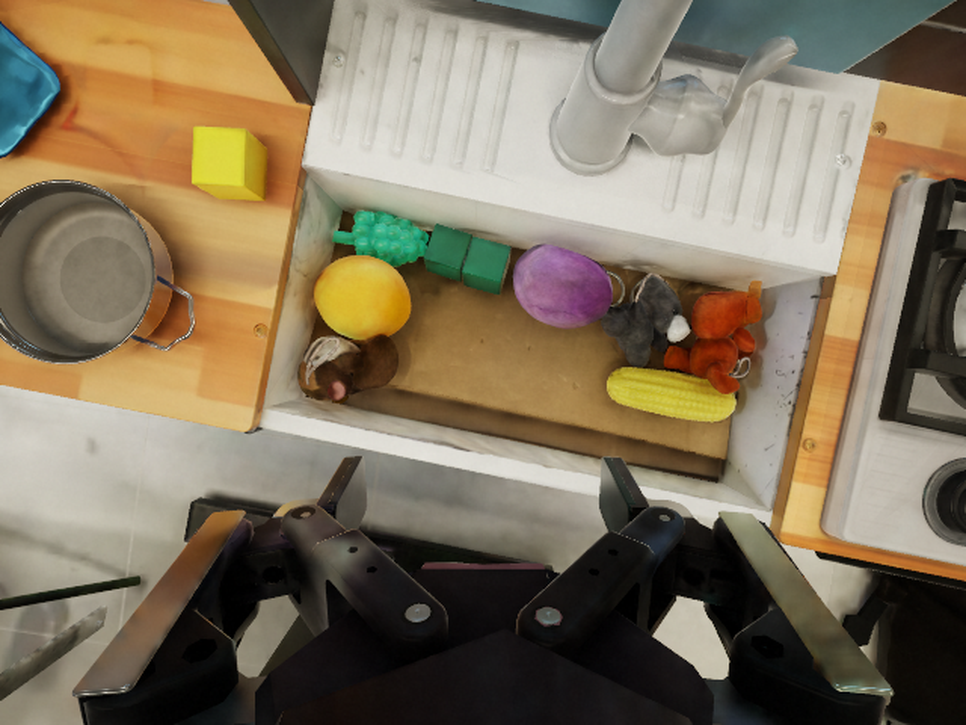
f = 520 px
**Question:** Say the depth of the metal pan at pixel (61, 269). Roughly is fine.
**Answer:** 31 cm.

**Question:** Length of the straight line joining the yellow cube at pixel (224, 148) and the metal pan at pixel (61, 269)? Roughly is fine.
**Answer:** 13 cm.

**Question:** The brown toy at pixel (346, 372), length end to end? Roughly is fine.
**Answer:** 7 cm.

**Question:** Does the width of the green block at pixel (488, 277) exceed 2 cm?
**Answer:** Yes.

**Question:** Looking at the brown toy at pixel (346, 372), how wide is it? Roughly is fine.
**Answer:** 4 cm.

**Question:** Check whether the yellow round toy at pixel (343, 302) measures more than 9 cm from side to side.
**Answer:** No.

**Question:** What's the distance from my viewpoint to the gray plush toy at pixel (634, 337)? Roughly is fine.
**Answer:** 38 cm.

